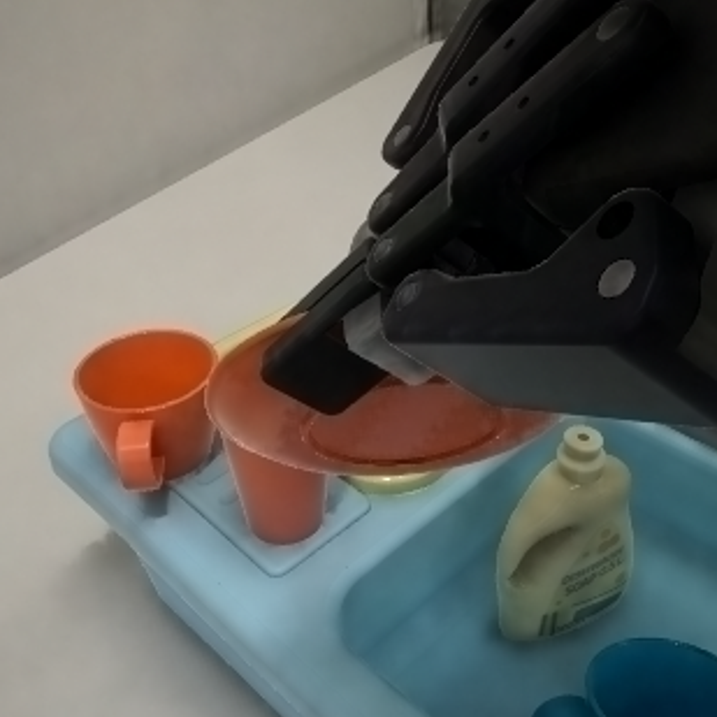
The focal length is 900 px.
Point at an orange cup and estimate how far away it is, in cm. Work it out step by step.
Pixel: (149, 397)
Edge pixels: (126, 334), (194, 470)
Size in pixels = √((194 - 126)² + (470 - 334)²) = 152 px
True size ≈ 6.6 cm
Depth = focal length × true size / size in pixels = 900 × 6.6 / 152 = 39.1 cm
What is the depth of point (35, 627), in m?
0.44
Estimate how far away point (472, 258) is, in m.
0.18
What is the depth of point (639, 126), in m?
0.13
